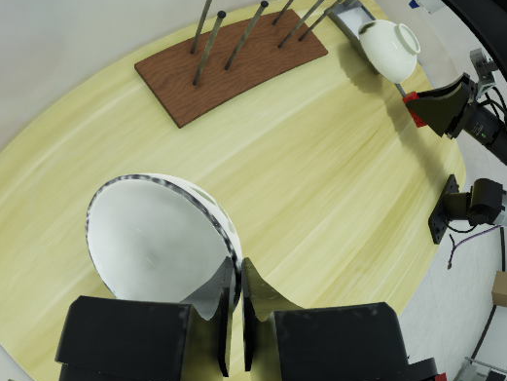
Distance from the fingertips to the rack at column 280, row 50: twelve inches.
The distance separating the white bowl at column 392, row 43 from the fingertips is fourteen inches.
